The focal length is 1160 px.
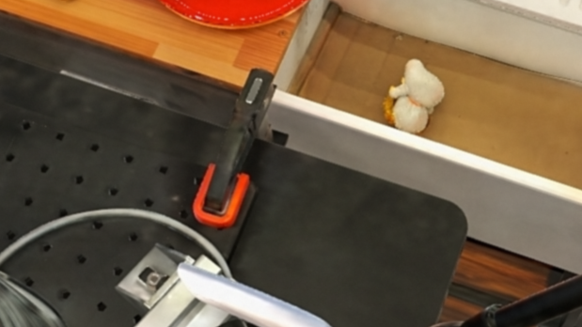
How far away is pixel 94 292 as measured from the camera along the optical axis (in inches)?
29.25

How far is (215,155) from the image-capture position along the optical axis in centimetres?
79.5

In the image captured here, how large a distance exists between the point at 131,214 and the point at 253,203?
80 mm

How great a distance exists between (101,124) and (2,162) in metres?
0.071

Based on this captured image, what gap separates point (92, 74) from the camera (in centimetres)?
113.8

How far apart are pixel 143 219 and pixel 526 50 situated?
0.478 m

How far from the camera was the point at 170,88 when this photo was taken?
3.598 ft

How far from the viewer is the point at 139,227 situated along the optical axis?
2.496 ft

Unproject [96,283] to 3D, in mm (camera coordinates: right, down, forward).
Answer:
(-124, 77, 746)

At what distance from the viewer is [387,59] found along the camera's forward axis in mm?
1129

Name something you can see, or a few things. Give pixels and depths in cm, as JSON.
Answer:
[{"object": "white doll", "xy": [421, 96], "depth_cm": 105.9}]

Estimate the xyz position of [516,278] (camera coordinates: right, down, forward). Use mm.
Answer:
(237, 121, 1210)

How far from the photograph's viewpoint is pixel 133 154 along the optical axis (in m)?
0.784

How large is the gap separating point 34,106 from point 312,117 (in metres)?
0.280

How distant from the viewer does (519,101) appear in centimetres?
109.6
